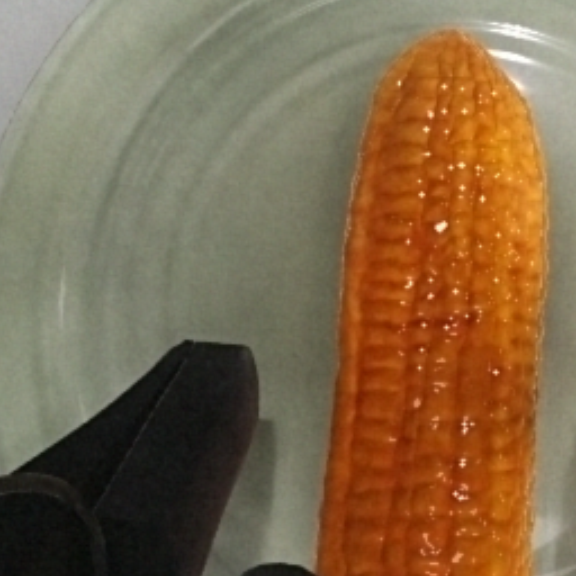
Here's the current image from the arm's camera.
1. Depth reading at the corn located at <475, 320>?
roughly 10.6 centimeters
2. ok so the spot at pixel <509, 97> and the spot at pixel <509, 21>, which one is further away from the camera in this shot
the spot at pixel <509, 21>
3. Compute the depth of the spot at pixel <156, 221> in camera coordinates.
roughly 16.0 centimeters
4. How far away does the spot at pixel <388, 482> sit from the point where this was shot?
roughly 10.7 centimeters
